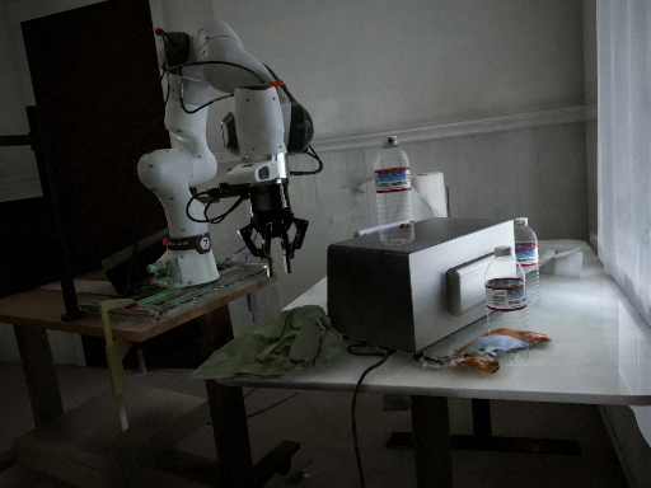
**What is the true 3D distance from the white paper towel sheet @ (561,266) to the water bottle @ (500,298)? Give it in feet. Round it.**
2 feet

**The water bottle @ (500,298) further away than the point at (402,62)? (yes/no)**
No

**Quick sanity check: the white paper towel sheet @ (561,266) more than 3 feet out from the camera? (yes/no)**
Yes

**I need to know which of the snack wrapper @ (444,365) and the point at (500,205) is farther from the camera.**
The point at (500,205)

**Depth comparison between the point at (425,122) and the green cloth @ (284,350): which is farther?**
The point at (425,122)

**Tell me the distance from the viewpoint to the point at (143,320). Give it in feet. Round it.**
4 feet

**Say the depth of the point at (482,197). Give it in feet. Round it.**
8 feet

